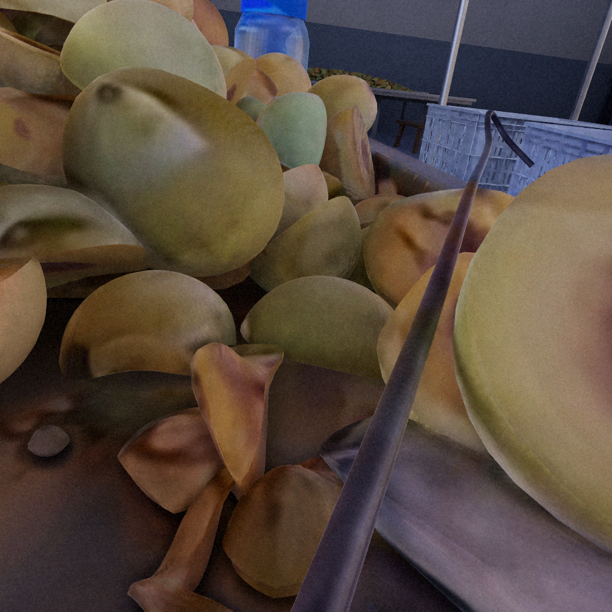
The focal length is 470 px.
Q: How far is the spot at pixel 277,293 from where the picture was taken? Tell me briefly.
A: 6.7 inches from the camera.
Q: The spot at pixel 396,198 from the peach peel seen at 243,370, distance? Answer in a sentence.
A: My estimate is 7.6 inches.
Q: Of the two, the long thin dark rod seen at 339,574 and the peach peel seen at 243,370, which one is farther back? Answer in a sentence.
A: The peach peel is more distant.
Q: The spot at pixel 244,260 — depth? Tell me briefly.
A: Somewhere near 7.1 inches.
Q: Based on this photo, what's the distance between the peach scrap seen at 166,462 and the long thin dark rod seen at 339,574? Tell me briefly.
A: Approximately 3.1 inches.
